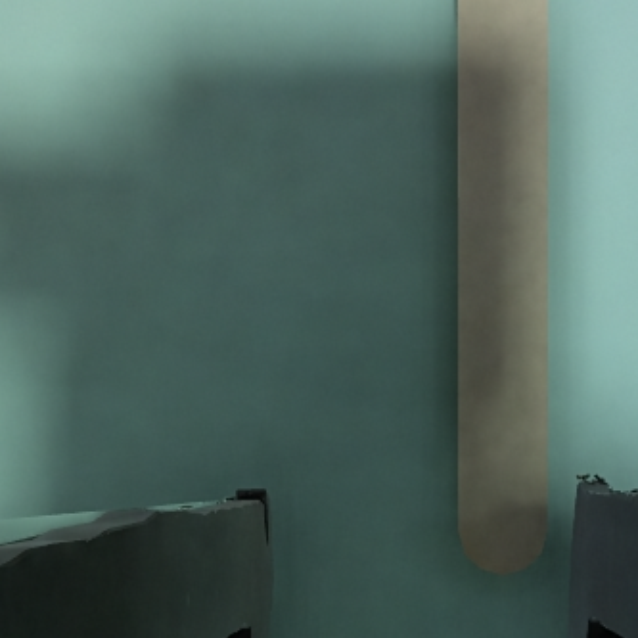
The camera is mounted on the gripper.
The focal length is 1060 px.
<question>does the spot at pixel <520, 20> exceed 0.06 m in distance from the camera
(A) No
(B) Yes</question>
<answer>B</answer>
